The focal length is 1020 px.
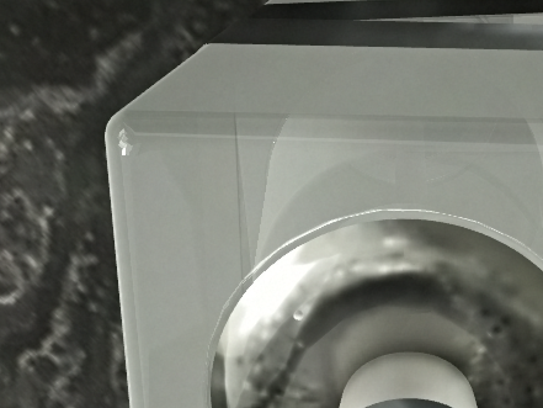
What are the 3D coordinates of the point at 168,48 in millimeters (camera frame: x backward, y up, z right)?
(-230, 33, -22)

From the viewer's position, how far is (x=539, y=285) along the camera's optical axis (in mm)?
75

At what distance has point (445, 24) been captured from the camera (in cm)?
12.8

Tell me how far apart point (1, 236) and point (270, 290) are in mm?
180

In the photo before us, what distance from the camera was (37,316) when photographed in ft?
0.827

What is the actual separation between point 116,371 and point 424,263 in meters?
0.189

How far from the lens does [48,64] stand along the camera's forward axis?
9.22 inches

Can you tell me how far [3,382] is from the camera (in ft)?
0.848

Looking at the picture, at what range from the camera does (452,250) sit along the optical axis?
0.075m

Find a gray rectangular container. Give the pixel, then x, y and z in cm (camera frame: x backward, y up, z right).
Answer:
[474, 184], at (-7.4, 0.1, 1.5)

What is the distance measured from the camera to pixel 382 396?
70 mm

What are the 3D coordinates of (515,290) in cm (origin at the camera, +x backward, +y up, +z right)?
(-7.5, -0.6, 1.8)

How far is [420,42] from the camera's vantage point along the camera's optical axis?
11.2cm
